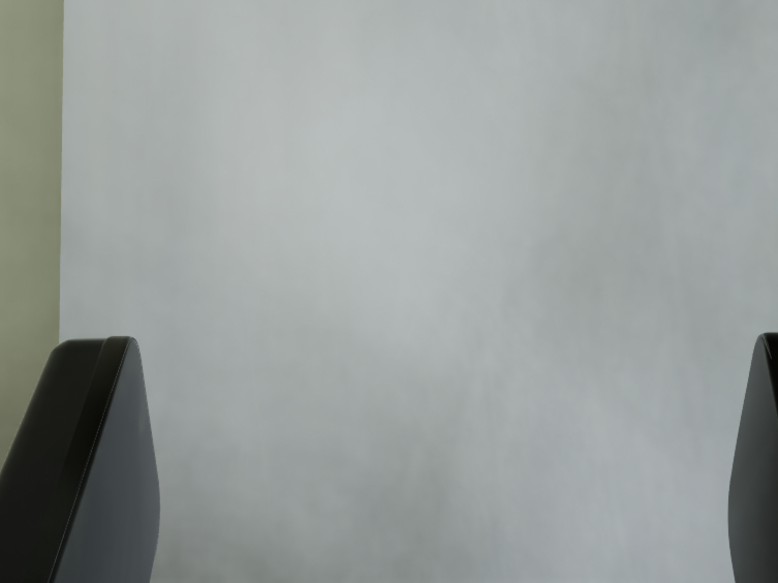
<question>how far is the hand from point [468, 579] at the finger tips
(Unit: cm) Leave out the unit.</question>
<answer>37.1</answer>
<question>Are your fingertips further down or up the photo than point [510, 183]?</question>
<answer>down</answer>
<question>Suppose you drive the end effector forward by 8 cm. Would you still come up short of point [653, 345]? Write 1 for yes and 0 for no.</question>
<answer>1</answer>
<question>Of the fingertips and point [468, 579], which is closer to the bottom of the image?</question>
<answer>point [468, 579]</answer>
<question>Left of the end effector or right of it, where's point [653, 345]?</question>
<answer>right</answer>
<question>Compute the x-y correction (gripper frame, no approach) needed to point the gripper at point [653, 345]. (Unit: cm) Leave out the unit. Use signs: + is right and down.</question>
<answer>7.3, 15.8</answer>
